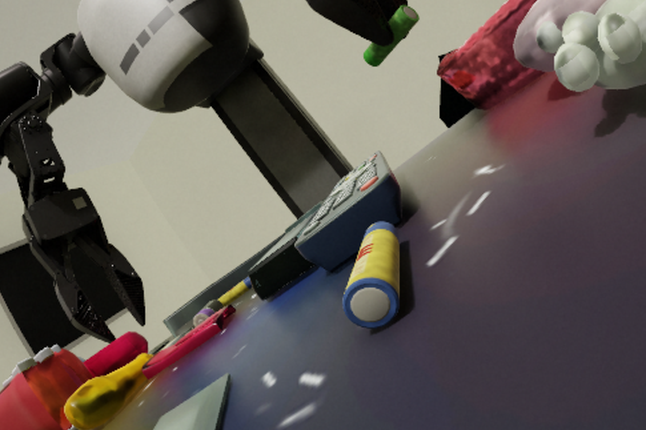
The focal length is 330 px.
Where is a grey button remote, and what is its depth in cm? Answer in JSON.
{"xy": [336, 233], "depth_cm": 12.0}
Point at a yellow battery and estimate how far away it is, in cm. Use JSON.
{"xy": [372, 302], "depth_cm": 5.5}
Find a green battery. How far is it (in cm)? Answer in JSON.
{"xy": [401, 16], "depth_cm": 17.9}
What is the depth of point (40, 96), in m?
0.312
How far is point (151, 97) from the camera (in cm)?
47.6
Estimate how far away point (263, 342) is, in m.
0.100
